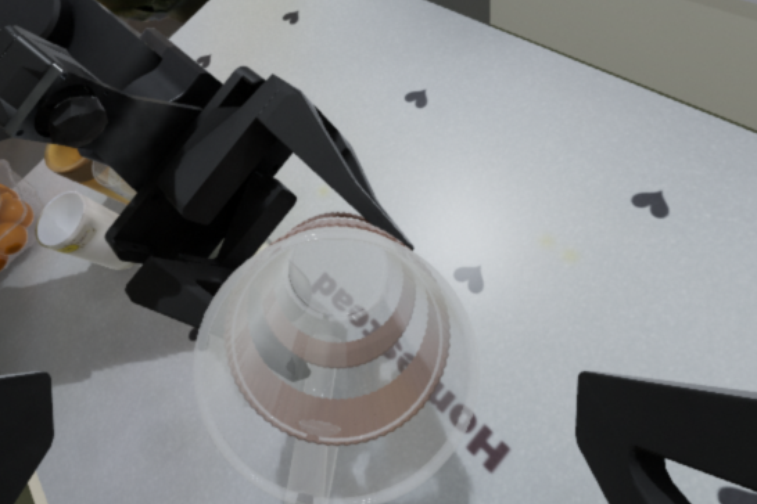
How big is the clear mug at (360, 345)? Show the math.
Actual span ≈ 7.2 cm
Opposite edges: (235, 470), (436, 270)
Apparent span = √((436 − 235)² + (470 − 270)²) = 284 px
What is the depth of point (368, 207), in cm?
16.5
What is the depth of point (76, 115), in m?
0.127
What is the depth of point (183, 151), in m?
0.183
